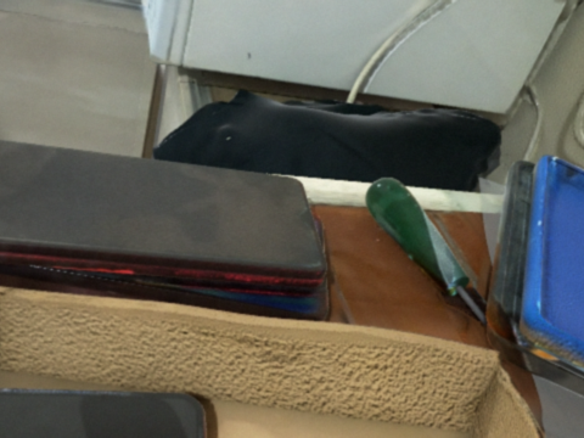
Q: Estimate the distance from the camera to the surface at (x=529, y=386). Round it.
A: ~29 cm
Q: How long would a straight line from the transparent phone case seen at (x=552, y=374) to the surface at (x=438, y=43) be? Round it.
A: ~54 cm
Q: How far is the surface at (x=280, y=404) from where the picture was taken? Round it.
A: ~24 cm
